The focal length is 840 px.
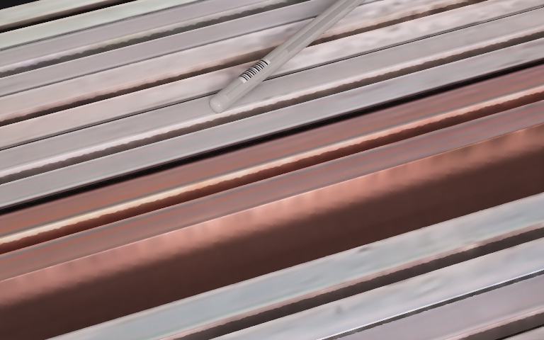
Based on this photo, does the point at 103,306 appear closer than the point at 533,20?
Yes

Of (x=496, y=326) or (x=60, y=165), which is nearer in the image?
(x=496, y=326)

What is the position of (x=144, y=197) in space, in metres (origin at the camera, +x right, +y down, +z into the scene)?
(-0.056, 0.012, 0.370)

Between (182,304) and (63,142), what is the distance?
0.111 metres

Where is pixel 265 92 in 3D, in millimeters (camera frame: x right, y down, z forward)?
(-3, -38, 410)

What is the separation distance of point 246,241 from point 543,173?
6.02 inches

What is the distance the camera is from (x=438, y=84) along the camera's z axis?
0.406 meters

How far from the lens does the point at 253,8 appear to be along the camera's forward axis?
459mm

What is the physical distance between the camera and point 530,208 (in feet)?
1.159

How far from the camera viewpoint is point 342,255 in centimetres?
34.3

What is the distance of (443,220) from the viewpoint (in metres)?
0.416

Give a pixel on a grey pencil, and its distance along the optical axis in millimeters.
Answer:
(287, 54), 418 millimeters

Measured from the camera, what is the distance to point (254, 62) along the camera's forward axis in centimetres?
42.5

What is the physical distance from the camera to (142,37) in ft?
1.474

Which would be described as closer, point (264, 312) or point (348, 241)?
point (264, 312)

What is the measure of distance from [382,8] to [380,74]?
49 millimetres

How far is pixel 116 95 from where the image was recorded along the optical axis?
1.387 feet

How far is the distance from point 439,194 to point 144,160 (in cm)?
14.0
